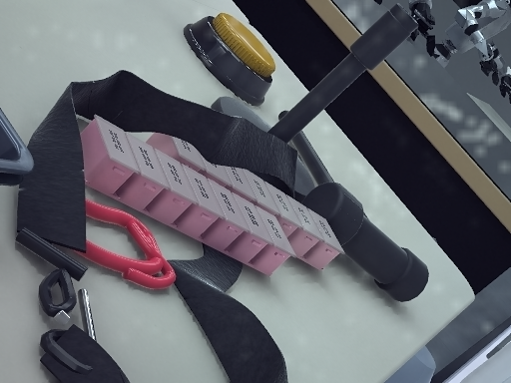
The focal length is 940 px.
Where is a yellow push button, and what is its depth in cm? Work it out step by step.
Position in the image: (245, 70)
Opposite edges: (198, 20), (268, 90)
Size in the image = sqrt((268 - 198)^2 + (90 - 20)^2) = 99 px
Actual size ≈ 7.7 cm
Depth = focal length * actual size / size in the image = 940 * 7.7 / 99 = 73.1 cm
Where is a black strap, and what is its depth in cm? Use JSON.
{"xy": [49, 182], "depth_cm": 36.4}
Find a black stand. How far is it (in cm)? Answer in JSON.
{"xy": [315, 102], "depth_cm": 64.1}
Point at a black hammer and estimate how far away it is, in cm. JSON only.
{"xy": [376, 261], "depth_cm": 62.4}
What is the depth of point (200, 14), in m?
0.838
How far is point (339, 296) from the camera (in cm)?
57.5
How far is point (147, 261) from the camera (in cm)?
39.3
